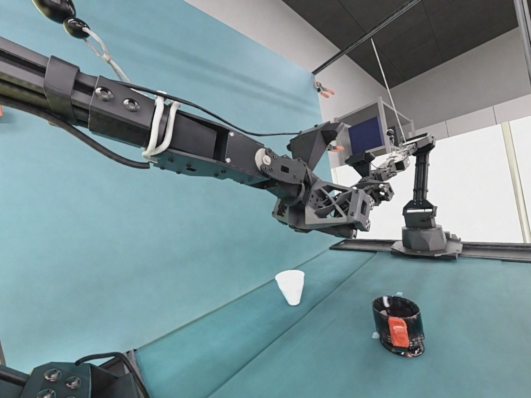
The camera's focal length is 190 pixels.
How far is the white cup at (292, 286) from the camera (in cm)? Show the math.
Physical size ≈ 6.5 cm
Edge pixels: (282, 291), (303, 281)
Size in pixels = √((303 − 282)² + (291 − 281)²) = 23 px
Distance = focal length × physical size / size in pixels = 190 × 6.5 / 23 = 53.7 cm
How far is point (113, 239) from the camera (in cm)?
45.1
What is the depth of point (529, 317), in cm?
35.7
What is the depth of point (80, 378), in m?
0.131
